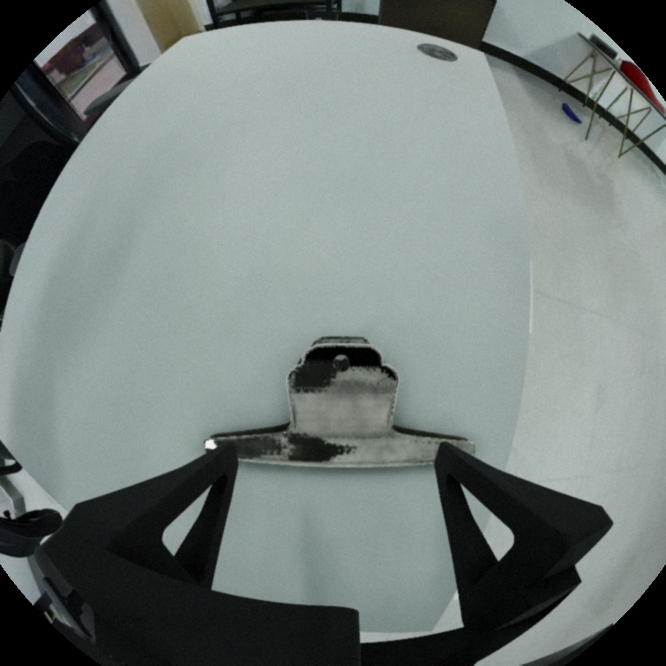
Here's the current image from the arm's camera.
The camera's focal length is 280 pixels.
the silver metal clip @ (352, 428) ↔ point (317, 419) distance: 0.021 metres
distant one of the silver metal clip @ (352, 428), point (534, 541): the silver metal clip @ (352, 428)
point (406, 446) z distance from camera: 0.154 metres
